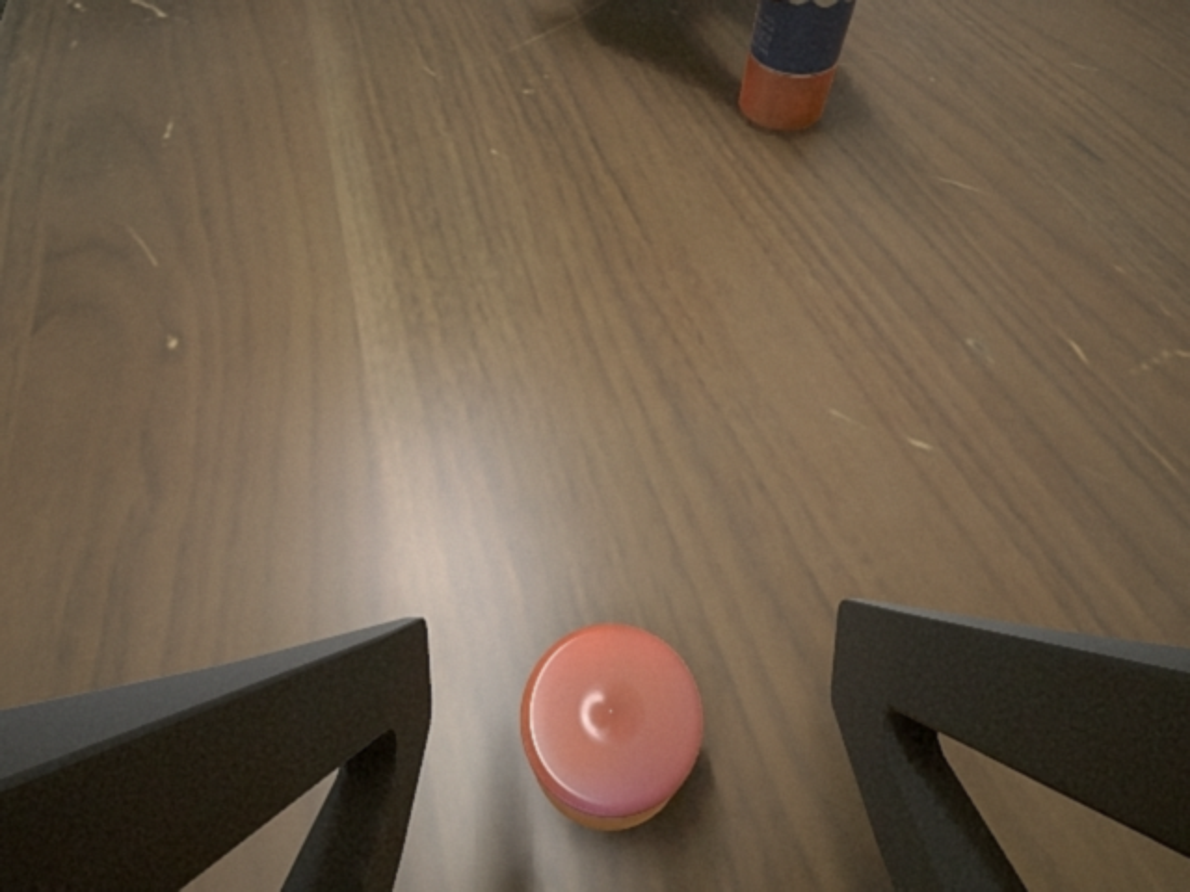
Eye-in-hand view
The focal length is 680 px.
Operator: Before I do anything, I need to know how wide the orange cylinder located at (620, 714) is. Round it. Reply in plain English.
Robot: The orange cylinder located at (620, 714): about 3 centimeters.
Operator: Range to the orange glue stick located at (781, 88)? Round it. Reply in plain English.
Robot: Somewhere near 20 centimeters.
